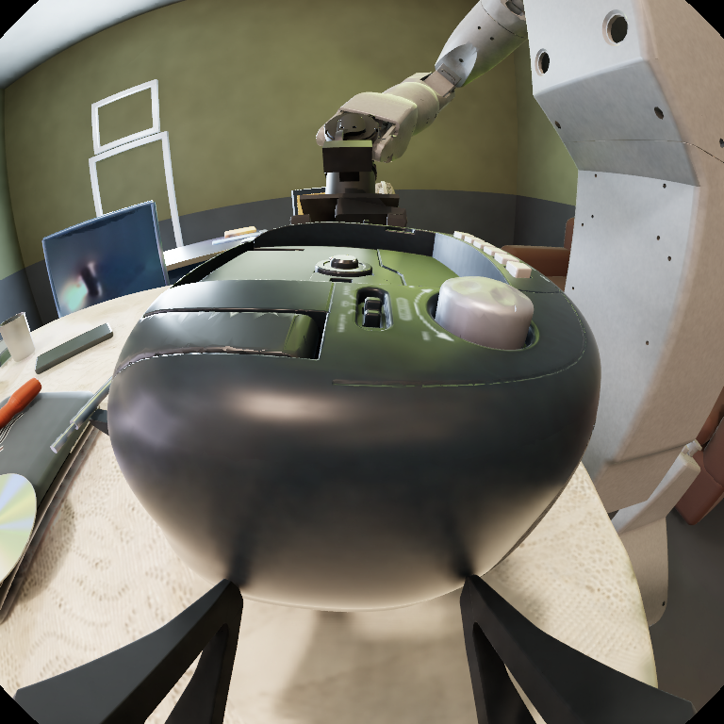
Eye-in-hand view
The black cd player at (362, 420) and the black phone at (55, 359) sit about 600 mm from each other.
The real-world distance between the silver metal cup at (20, 338) and the red handled screwdriver at (21, 399) is approximately 355 mm.
The distance between the lens and the silver metal cup at (20, 338) is 403 mm.
The z-distance from the camera to the surface at (297, 553) is 63 mm.
The segment joining the surface at (560, 419) and the surface at (244, 719) has a length of 181 mm.
Looking through the camera, the black cd player at (362, 420) is about 57 mm away.
From the surface at (479, 637) to the surface at (297, 553) it is 59 mm.
